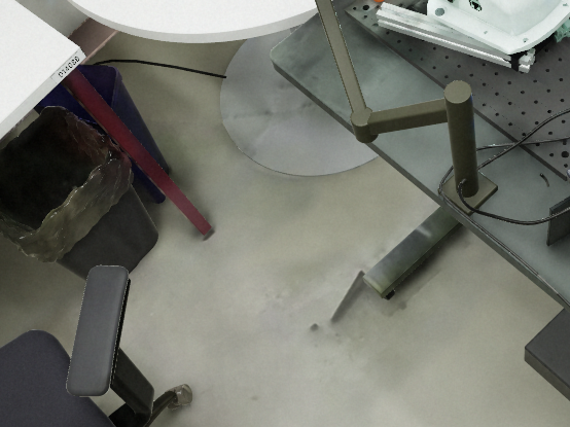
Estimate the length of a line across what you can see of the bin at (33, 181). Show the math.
Actual span ≈ 43.2 cm
Edges: (7, 143), (139, 261)
Span in the image = √((139 - 7)² + (261 - 143)²) = 177 px
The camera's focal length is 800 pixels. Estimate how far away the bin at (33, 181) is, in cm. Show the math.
Depth = focal length × actual span / span in the image = 800 × 43.2 / 177 = 195.3 cm
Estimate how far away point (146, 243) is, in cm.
208.3
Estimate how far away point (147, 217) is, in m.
2.040
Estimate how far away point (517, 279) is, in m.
1.926
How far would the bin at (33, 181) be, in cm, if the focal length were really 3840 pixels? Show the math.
Depth = focal length × actual span / span in the image = 3840 × 43.2 / 177 = 937.2 cm
